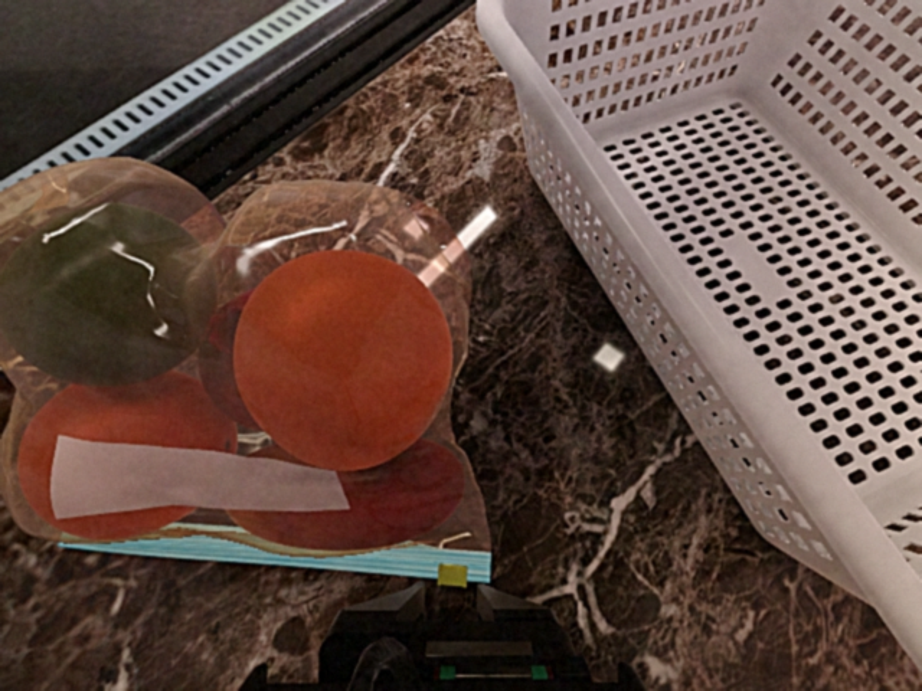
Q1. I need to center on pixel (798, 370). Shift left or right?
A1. It's right for pixel (798, 370).

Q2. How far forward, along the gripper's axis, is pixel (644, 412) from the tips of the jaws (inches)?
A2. Something like 1.2 inches.

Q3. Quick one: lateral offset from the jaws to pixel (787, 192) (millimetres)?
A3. Maybe 237 millimetres to the right.

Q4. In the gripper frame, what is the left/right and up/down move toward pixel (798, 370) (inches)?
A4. Go 8.0 inches to the right and 4.2 inches up.

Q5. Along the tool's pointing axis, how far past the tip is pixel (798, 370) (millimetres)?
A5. Roughly 38 millimetres ahead of the tips.

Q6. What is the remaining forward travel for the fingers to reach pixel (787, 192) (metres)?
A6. I'd say 0.079 metres.

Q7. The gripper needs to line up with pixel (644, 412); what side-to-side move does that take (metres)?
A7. Approximately 0.108 metres to the right.

